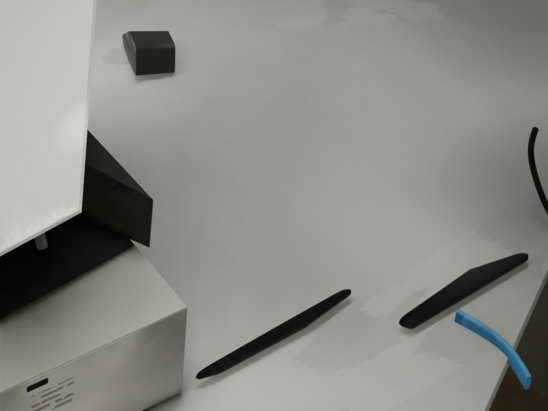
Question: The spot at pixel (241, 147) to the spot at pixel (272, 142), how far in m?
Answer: 0.03 metres.

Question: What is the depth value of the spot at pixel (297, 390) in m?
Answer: 1.77 metres.

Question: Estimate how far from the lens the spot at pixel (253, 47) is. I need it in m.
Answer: 2.08 metres.

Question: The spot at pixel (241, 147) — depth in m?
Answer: 1.98 metres.

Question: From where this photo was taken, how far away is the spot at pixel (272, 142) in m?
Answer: 1.99 metres.

